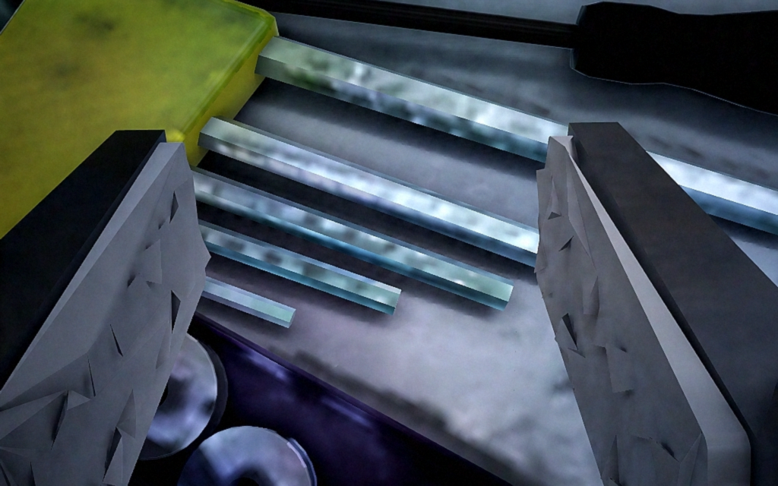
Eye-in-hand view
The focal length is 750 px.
How far away is the black screwdriver from the hand's fingertips (centimetres)? Answer in a sentence.
Right now, the black screwdriver is 7.5 cm from the gripper tips.
how far to strafe and how far to raise or lower to aim at point x=348, y=257
In centimetres, please. Answer in a sentence.
The lateral and vertical move bringing the gripper in line with point x=348, y=257 is 0.5 cm to the left and 3.1 cm down.
Ignoring left-right and up-down, how far ahead of the fingers along the gripper's axis is point x=728, y=130 (centimetres)? Answer in a sentence.
The along-axis distance from the fingertips to point x=728, y=130 works out to 5.8 cm.
